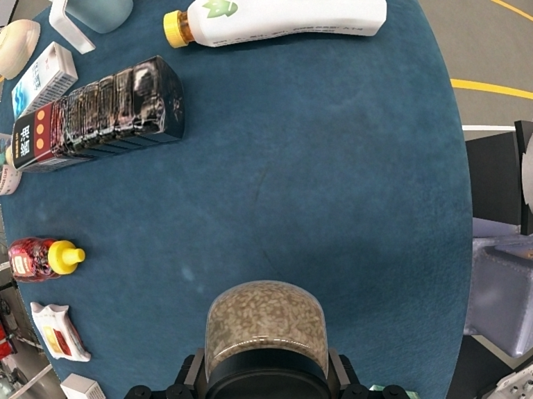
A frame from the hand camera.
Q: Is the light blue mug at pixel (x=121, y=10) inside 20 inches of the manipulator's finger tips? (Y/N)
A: Y
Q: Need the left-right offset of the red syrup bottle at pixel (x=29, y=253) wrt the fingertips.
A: left: 11.9 inches
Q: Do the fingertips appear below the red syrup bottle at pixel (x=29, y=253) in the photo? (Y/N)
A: Y
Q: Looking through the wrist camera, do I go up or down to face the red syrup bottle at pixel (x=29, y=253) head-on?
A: up
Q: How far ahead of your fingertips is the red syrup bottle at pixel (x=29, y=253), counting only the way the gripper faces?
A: 3.0 inches
